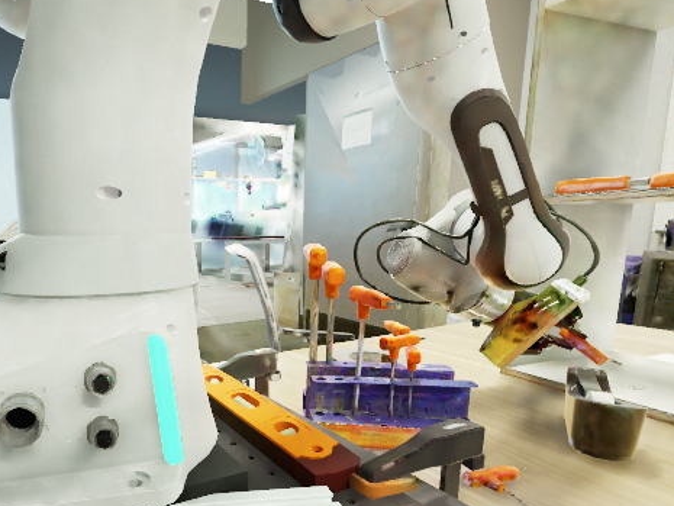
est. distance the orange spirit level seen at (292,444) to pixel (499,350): 20.3 in
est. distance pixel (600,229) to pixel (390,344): 24.7 in
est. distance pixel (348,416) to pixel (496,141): 14.1 in
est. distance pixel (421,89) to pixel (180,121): 16.6 in
